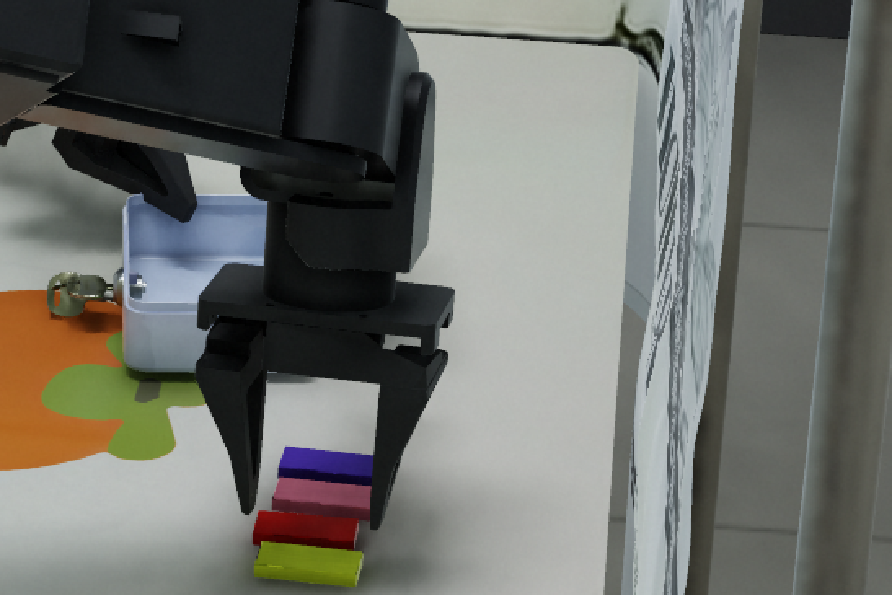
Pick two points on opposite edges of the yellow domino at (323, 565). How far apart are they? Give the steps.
Actual size ≈ 4.5 cm
Edges: (256, 558), (360, 569)
Apparent size = √((360 − 256)² + (569 − 558)²) = 105 px
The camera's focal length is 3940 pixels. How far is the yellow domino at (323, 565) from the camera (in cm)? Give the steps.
Distance from the camera = focal length × actual size / apparent size = 3940 × 4.5 / 105 = 168.9 cm
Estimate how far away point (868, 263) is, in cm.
112.6
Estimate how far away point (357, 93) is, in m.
1.579
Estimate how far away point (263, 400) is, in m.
1.717
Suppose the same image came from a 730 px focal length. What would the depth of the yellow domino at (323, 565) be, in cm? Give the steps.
Distance from the camera = focal length × actual size / apparent size = 730 × 4.5 / 105 = 31.3 cm
